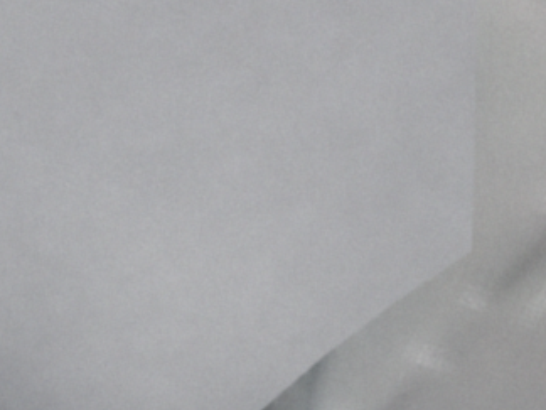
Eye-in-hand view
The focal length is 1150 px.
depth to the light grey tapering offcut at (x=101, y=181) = 10.0 centimetres
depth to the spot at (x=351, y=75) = 9.6 centimetres
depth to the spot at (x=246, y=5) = 9.3 centimetres
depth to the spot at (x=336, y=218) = 10.3 centimetres
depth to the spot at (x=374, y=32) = 9.4 centimetres
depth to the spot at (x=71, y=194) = 10.1 centimetres
